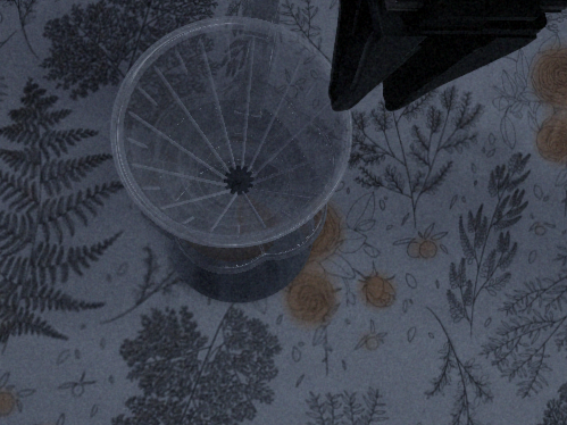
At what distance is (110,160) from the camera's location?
2.658 ft

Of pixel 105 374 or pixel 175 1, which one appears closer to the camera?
pixel 105 374

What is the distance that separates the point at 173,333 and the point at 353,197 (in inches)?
5.24

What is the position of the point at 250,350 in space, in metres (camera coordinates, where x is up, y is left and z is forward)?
(-0.079, 0.019, 0.782)

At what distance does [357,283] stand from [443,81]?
0.257 meters

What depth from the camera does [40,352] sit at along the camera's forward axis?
782 mm

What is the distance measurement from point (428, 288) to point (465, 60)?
0.906 ft

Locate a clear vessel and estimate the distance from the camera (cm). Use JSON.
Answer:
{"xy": [275, 75], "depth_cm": 62.4}

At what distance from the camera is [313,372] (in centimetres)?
77.8

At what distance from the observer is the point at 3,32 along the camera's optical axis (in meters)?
0.831

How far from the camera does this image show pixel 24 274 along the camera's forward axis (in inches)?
31.24

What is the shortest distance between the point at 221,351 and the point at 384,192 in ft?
0.442

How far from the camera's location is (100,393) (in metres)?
0.776

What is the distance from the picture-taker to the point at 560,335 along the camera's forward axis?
2.566 ft

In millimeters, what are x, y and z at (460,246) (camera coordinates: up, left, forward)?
(-20, -105, 795)

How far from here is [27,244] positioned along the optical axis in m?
0.798
